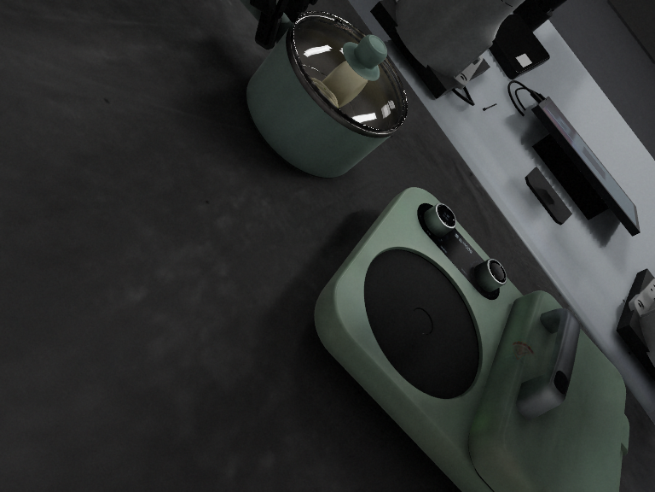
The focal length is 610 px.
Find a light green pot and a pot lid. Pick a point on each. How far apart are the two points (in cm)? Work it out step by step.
Light green pot: at (332, 141), depth ≈ 62.9 cm
Pot lid: at (365, 90), depth ≈ 62.4 cm
Difference across the image ≈ 6.1 cm
Depth difference = 62.9 − 62.4 = 0.5 cm
Distance = √(difference across the image² + depth difference²) = √(6.1² + 0.5²) = 6.1 cm
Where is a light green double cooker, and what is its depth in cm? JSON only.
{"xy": [478, 336], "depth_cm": 63.5}
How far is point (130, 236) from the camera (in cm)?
50.1
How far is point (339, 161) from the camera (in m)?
0.66
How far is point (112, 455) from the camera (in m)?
0.41
